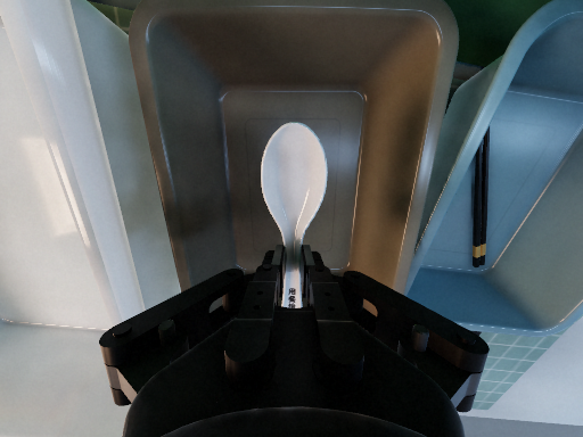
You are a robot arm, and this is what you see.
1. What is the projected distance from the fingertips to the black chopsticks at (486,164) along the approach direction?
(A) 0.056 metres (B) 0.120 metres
(B) 0.120 metres
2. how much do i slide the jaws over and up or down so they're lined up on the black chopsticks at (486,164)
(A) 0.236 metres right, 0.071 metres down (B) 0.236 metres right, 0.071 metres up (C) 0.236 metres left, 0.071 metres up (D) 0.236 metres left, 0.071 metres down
(B) 0.236 metres right, 0.071 metres up
